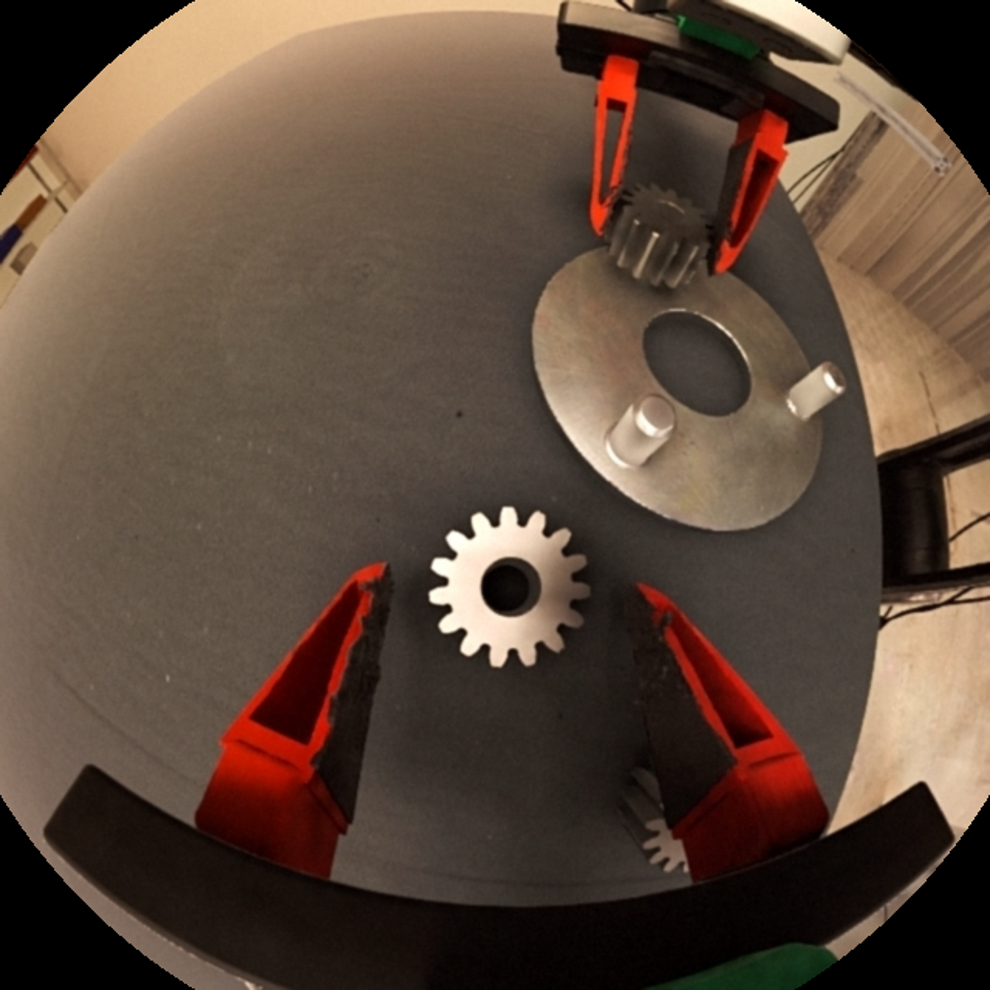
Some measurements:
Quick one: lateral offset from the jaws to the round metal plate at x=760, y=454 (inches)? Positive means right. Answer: 3.8
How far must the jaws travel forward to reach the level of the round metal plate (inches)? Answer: 1.7
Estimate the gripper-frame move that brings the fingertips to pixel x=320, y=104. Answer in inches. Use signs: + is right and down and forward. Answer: (-6.9, -12.4, 10.3)
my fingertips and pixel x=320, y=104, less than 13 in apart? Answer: No.
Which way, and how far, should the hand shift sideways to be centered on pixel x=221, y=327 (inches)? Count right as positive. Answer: -5.5
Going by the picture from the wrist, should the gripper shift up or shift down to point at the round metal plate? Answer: up
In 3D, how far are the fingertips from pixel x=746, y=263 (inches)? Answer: 8.6
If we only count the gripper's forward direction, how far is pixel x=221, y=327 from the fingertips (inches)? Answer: 3.2
